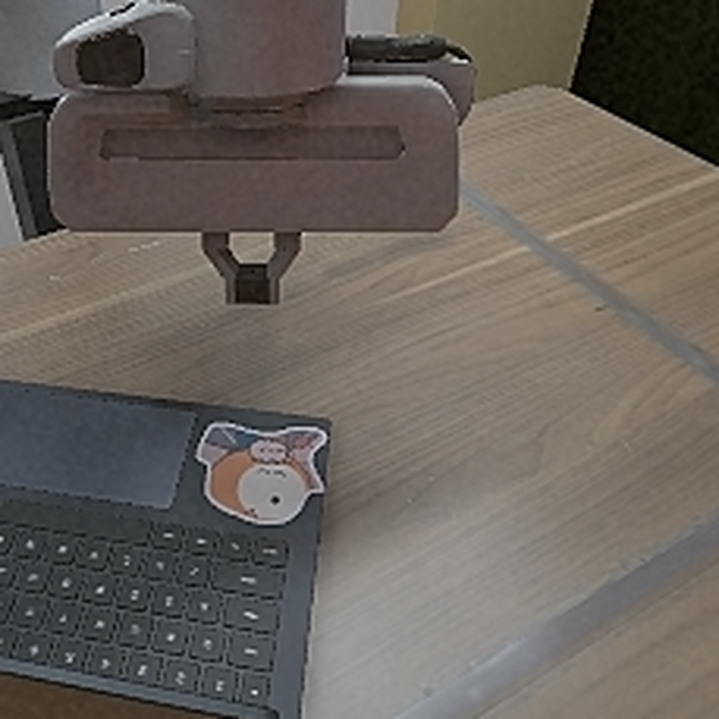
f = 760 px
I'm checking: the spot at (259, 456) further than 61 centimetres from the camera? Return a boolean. False
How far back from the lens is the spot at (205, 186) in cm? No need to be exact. 35 centimetres.
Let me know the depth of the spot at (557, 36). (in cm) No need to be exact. 190 centimetres.
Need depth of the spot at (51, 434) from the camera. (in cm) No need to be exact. 46 centimetres.
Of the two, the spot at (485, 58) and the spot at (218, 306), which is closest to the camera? The spot at (218, 306).
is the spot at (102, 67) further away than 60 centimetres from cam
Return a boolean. False
